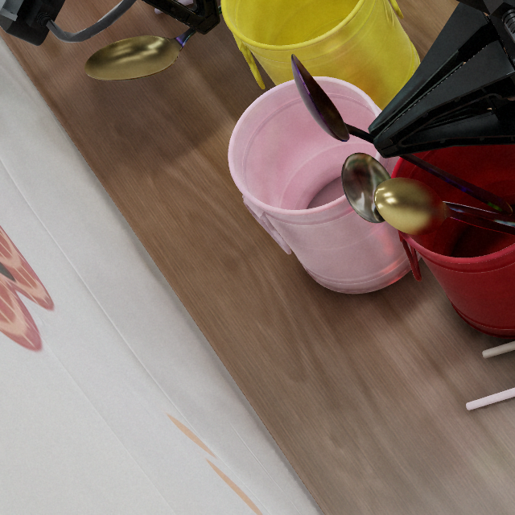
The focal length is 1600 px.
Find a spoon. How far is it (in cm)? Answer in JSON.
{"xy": [154, 58], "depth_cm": 99.9}
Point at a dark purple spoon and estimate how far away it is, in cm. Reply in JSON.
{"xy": [331, 121], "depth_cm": 73.8}
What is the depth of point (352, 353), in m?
0.938
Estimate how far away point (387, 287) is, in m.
0.952
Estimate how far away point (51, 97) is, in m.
1.092
